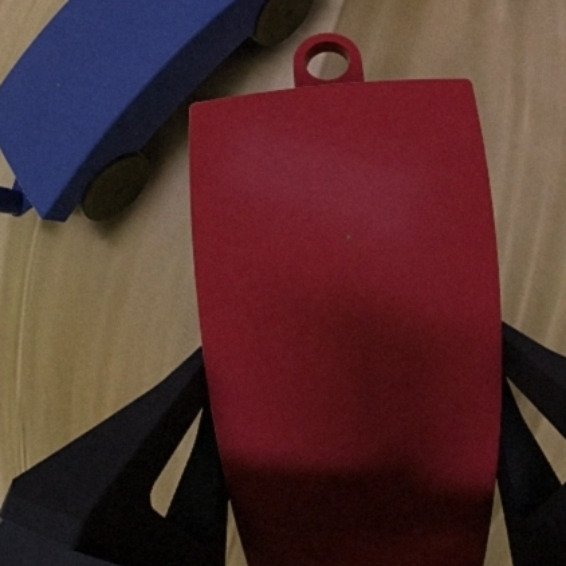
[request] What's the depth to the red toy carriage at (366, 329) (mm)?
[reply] It's about 83 mm away.
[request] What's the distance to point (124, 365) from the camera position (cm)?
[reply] Roughly 16.3 cm.
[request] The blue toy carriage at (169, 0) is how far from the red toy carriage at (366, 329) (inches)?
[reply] About 4.9 in apart.
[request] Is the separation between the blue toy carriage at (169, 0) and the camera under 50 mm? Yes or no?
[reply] no
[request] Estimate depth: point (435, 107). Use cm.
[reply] The depth is 7.6 cm.
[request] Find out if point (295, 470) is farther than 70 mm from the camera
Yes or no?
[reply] yes
